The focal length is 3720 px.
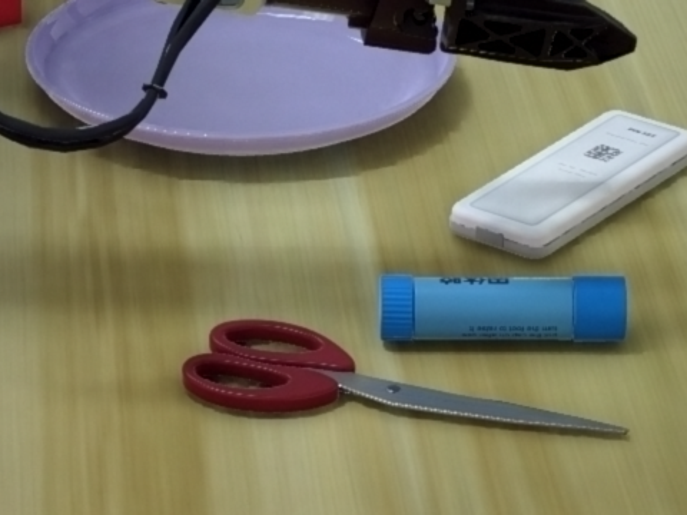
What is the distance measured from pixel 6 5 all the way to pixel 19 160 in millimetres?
152

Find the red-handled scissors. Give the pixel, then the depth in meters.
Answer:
(335,368), 1.451 meters

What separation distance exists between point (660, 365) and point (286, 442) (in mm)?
161

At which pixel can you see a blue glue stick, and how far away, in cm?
(452,303), 147.3 cm

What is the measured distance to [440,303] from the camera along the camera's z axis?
1.473 metres

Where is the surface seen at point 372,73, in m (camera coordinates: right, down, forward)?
(0.014, -0.085, 1.716)

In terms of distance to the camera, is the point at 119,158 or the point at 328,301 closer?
the point at 328,301

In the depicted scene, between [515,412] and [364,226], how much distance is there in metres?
0.179

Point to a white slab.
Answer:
(641, 149)

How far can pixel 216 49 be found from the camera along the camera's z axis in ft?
5.708

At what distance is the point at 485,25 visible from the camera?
1441 mm

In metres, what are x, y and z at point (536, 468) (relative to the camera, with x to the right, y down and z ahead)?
(0.072, 0.079, 1.396)

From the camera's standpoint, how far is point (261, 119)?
166.9 cm

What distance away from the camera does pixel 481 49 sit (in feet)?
4.737

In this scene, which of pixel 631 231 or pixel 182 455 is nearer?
pixel 182 455

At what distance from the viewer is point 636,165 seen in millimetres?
1608

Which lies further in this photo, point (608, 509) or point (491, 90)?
point (491, 90)

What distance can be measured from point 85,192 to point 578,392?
0.885ft

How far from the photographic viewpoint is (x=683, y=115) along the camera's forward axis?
5.536ft

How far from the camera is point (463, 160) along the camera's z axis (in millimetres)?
1641
